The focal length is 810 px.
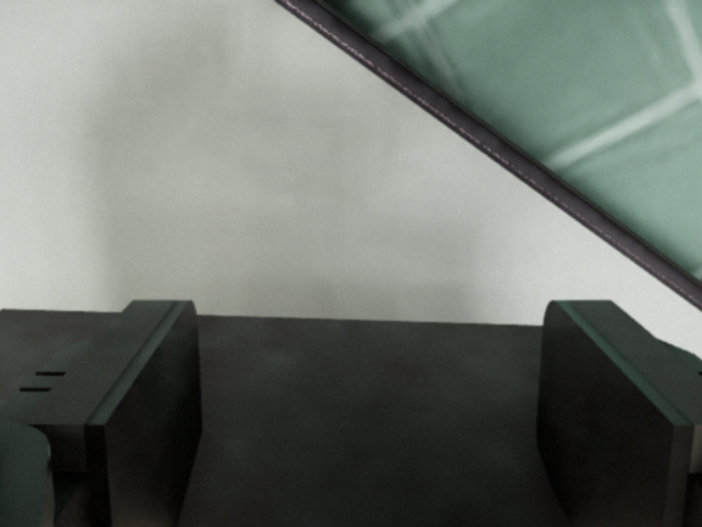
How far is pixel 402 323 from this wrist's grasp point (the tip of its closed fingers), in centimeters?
3.3

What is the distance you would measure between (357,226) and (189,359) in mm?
71

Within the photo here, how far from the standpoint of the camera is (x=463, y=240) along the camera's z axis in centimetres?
16.1

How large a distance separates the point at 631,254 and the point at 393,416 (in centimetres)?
7.7

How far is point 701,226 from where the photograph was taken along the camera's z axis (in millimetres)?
167

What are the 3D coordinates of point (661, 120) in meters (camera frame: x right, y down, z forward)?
(0.059, -0.027, 0.156)

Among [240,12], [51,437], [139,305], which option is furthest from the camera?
[240,12]

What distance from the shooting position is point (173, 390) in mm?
86

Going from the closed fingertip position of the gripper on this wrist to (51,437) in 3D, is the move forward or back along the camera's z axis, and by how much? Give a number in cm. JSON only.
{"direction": "back", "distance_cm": 3.4}

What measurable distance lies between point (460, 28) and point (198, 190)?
0.058 metres

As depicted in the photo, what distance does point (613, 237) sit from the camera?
0.159m

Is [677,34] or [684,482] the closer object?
[684,482]

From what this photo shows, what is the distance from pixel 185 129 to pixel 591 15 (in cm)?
7.7

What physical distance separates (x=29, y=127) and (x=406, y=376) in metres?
0.086

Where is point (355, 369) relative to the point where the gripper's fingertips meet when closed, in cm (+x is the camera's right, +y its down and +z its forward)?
(-0.2, 0.0, 2.0)

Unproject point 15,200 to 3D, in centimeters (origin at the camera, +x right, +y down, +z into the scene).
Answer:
(-6.5, -1.2, 15.6)

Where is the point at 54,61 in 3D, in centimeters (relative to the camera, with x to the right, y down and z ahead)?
(-5.3, -3.6, 14.3)

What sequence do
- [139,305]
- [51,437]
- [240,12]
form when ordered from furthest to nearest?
1. [240,12]
2. [139,305]
3. [51,437]

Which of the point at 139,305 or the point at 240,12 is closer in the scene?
the point at 139,305

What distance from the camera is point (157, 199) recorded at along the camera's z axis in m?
0.156

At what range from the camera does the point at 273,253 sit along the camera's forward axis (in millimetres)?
162

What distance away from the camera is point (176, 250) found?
16.2cm

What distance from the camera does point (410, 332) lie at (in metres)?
0.125

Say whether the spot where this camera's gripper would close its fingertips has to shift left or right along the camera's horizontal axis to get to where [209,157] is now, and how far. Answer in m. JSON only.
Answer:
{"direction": "left", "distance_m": 0.029}

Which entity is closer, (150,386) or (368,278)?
(150,386)

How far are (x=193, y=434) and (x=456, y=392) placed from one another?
0.037m

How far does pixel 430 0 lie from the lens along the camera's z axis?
145 millimetres
